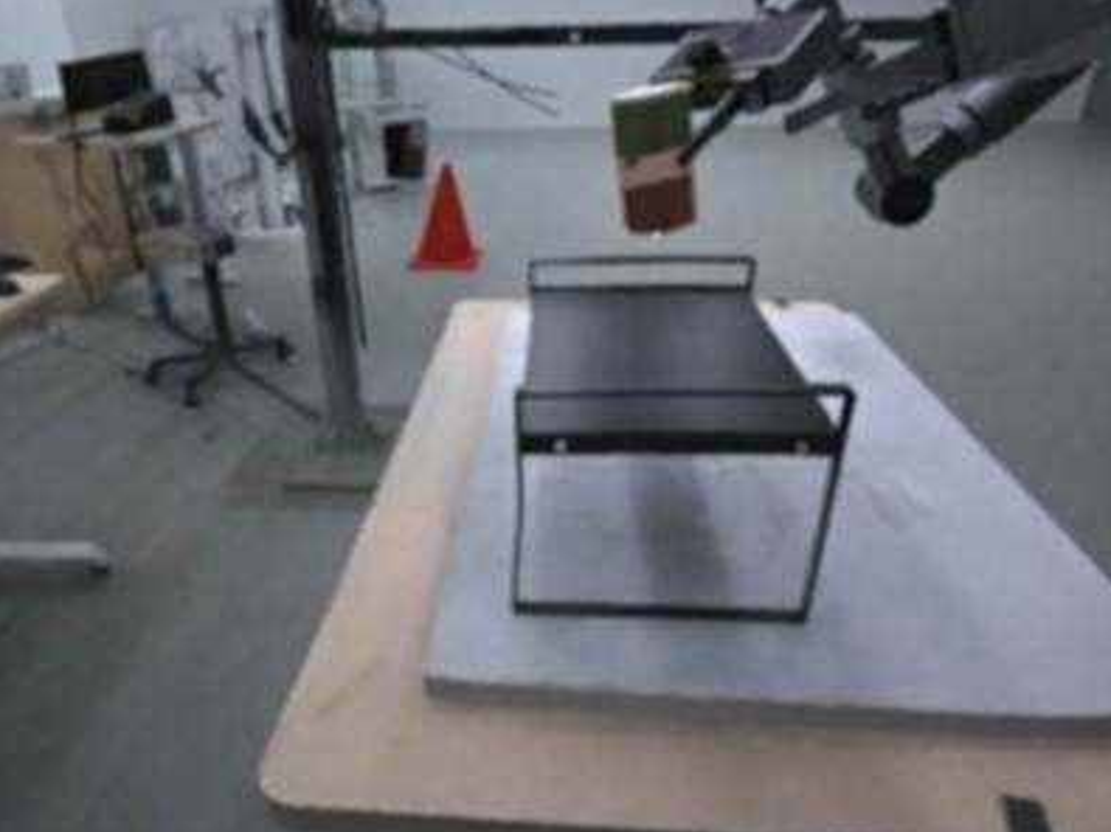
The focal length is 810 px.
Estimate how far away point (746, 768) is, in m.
0.50
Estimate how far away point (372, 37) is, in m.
1.74
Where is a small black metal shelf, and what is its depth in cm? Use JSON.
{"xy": [583, 364], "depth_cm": 62.9}
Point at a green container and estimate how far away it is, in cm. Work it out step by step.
Location: (645, 200)
Edges: (650, 87), (658, 235)
Apparent size = √((658 − 650)² + (235 − 87)²) = 148 px
Physical size ≈ 12.8 cm
Distance from the camera = focal length × physical size / apparent size = 810 × 12.8 / 148 = 70.1 cm
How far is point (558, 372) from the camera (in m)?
0.62
